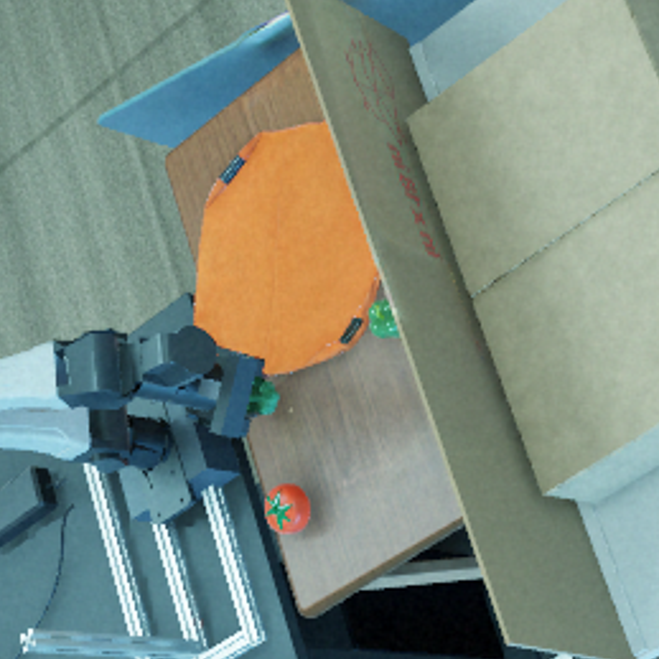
What's the distance to the shipping box near (634, 171) from the camera position?
[A] 4.64 metres
[B] 1.23 metres
[C] 2.39 metres
[D] 0.63 metres
=> C
Give the depth of point (451, 451) relative to the camera.
[A] 2.29 metres
[B] 4.71 metres
=> A
How far into the scene is point (619, 639), counting from the camera?
[A] 2.40 metres
[B] 0.97 metres
[C] 1.52 metres
=> A
Estimate how far point (451, 451) lies from the shipping box near (634, 171) in the physical scene.
[A] 0.65 metres
[B] 0.38 metres
=> B
Tell me whether point (11, 108) is closer to the camera than point (436, 568).
[A] Yes
[B] No
=> B
